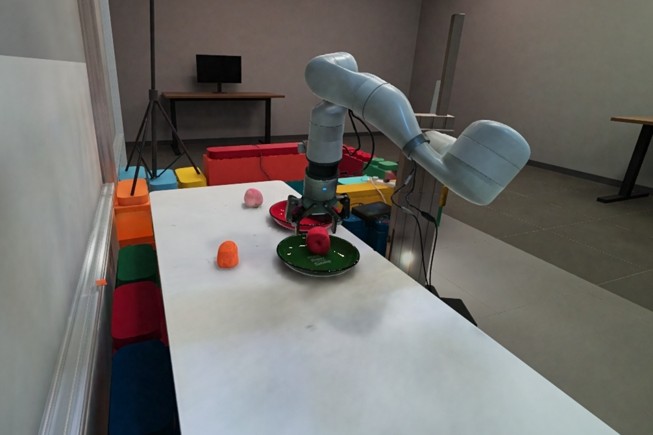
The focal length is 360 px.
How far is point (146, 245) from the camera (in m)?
1.496
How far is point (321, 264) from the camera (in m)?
0.964
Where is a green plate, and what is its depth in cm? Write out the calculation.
Position in the image: (325, 265)
Edge pixels: (276, 252), (359, 258)
Apparent size = √((359 − 276)² + (258 − 252)²) = 83 px
Real size ≈ 21.9 cm
Distance = focal length × real size ÷ apparent size = 360 × 21.9 ÷ 83 = 95.0 cm
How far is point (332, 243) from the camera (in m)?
1.060
